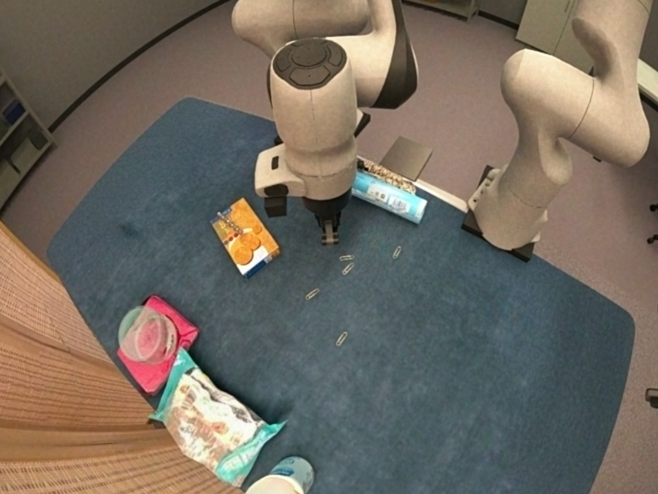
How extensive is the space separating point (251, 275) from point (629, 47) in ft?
2.461

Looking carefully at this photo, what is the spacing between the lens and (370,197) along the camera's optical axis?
65.2 cm

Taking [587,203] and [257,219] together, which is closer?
[257,219]

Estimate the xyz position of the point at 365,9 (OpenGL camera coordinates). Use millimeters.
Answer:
(57, 413, -439)

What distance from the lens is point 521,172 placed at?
1.486ft

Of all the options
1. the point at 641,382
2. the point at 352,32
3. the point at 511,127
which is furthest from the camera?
the point at 511,127

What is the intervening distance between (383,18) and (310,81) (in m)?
0.145

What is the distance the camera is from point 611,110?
0.272 m

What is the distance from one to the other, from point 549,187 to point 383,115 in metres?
1.660

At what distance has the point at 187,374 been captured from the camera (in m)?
0.506

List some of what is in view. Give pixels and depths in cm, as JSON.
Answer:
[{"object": "clear plastic jar", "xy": [169, 347], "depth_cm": 52.1}, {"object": "blue cylinder", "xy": [369, 189], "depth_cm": 64.6}]

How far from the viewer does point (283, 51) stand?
0.847 ft

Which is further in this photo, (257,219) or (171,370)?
(257,219)

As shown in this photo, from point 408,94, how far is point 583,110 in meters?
0.244

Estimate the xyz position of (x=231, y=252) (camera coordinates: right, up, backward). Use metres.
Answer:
(-0.197, -0.011, -0.621)

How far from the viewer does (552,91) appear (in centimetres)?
30.8

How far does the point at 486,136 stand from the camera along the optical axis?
70.43 inches

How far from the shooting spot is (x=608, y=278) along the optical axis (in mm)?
1285
